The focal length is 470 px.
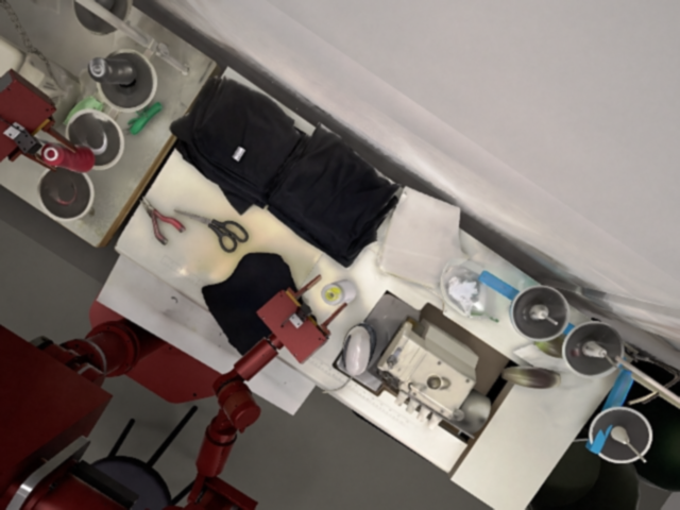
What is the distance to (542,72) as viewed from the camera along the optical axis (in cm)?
40.5

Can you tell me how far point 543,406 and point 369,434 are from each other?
975mm

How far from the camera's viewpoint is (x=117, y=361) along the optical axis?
1167mm

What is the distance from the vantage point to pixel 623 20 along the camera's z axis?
0.296m

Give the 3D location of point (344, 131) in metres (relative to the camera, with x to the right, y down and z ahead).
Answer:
(0.012, -0.310, 1.188)

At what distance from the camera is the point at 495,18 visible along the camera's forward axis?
1.231ft

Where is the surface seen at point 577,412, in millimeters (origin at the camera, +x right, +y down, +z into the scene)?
(569, 378, 1137)

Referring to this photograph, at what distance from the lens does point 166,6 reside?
3.750 ft

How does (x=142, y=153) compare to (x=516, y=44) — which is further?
(x=142, y=153)

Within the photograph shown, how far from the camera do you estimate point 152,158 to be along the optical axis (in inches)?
44.89

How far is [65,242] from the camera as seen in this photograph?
193.9 centimetres

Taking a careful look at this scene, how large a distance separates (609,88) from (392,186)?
27.92 inches

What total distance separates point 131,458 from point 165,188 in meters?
0.933

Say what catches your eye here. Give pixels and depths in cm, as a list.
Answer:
- red thread cone [61, 159]: 84.6 cm
- folded black garment [347, 202]: 107.8 cm
- cream overlock sewing machine [400, 343]: 104.0 cm
- thread stand [528, 305]: 101.5 cm

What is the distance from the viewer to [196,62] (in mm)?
1128

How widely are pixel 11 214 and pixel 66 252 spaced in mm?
273

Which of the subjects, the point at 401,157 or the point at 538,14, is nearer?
the point at 538,14

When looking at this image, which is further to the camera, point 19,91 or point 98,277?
point 98,277
